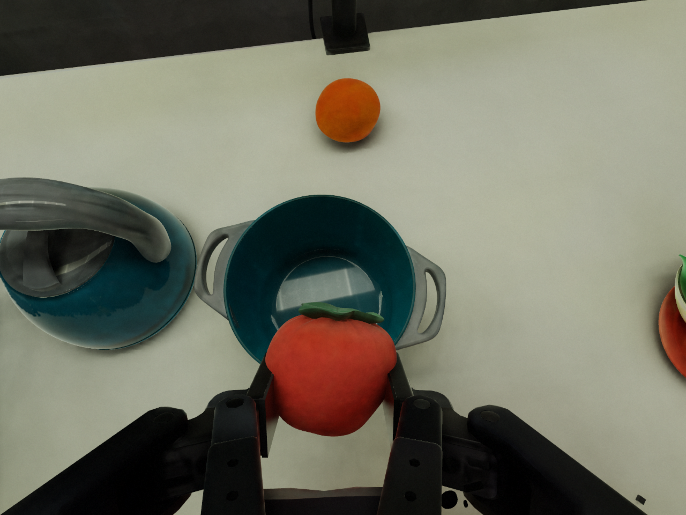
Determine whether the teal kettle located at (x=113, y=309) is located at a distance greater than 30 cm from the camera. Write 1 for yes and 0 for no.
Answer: 0
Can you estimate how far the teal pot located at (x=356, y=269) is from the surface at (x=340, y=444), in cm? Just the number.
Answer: 13.2
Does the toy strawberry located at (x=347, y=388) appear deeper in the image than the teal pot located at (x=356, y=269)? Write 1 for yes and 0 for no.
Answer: 0
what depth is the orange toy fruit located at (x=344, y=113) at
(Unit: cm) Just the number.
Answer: 30.2
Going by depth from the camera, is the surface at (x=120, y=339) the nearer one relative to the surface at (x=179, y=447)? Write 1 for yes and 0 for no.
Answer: 0
